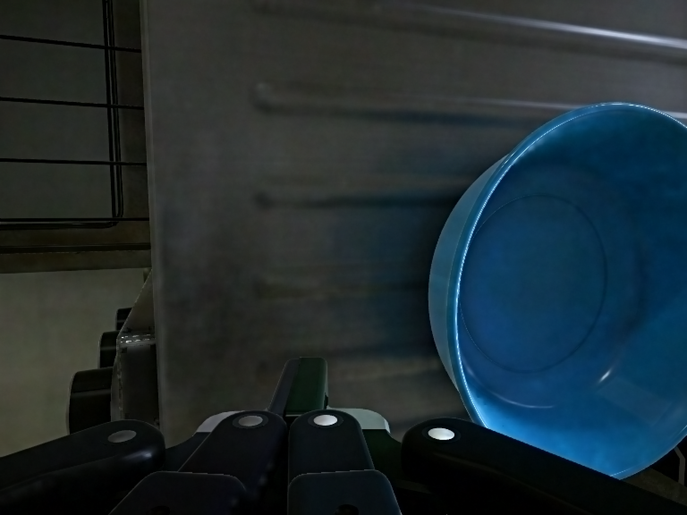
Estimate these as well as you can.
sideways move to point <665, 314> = Right: 13.0 centimetres.
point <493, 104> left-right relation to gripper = Right.
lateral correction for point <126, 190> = Left.
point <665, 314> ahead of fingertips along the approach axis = 5.6 centimetres.
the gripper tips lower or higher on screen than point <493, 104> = Lower.
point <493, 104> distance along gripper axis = 5.3 centimetres.
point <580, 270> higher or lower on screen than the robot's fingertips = Higher.
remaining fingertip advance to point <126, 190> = 18.3 centimetres.
